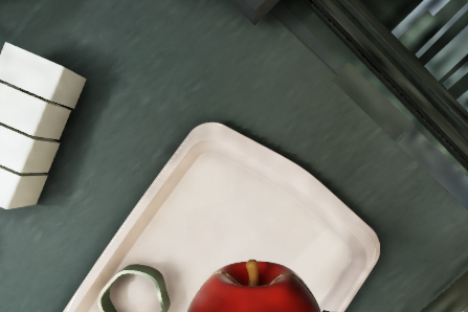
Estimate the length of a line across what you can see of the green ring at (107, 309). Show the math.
Physical span ≈ 4.3 cm
Edges: (98, 305), (166, 287)
Apparent span = √((166 − 98)² + (305 − 287)²) = 70 px
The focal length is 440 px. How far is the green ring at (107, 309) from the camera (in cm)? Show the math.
Depth = focal length × physical span / apparent span = 440 × 4.3 / 70 = 27.0 cm
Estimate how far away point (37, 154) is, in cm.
27.1
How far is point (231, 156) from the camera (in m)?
0.29
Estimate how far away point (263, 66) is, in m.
0.30
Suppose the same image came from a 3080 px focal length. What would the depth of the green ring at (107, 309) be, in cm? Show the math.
Depth = focal length × physical span / apparent span = 3080 × 4.3 / 70 = 189.2 cm
